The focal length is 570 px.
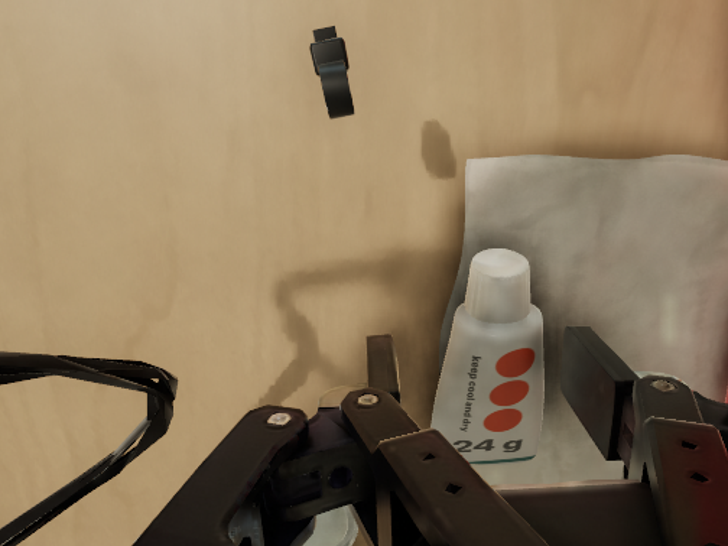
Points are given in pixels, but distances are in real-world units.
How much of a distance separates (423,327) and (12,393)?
13.5cm

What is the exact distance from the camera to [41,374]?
94 mm

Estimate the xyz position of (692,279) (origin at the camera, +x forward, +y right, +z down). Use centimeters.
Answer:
(17.1, 10.1, 0.2)

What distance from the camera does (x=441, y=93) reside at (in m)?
0.16

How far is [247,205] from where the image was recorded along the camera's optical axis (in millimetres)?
169

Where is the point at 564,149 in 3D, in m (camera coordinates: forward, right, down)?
(0.163, 0.057, -0.035)

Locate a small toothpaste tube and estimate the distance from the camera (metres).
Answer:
(506,405), 0.171 metres

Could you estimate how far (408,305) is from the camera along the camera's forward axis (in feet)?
0.58

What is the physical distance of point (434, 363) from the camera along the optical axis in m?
0.18

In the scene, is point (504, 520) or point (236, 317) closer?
point (504, 520)

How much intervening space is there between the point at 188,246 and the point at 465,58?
96 millimetres

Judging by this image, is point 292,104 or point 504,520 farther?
point 292,104

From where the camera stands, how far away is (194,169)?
166mm

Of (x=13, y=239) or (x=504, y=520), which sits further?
(x=13, y=239)

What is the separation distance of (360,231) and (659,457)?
4.09 inches

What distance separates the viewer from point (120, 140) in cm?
16.4

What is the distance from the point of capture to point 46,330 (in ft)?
0.59

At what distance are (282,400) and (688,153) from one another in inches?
5.70
